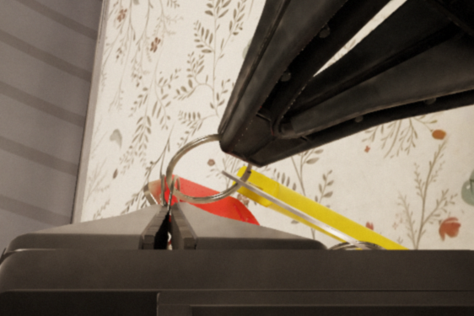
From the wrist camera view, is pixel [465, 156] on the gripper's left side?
No
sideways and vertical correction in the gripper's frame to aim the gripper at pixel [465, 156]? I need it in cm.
right: 14.8, then down: 4.8
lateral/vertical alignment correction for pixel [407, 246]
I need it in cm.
right: 12.1, then down: 9.3
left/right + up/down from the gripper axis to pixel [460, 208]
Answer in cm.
right: 14.2, then down: 6.9
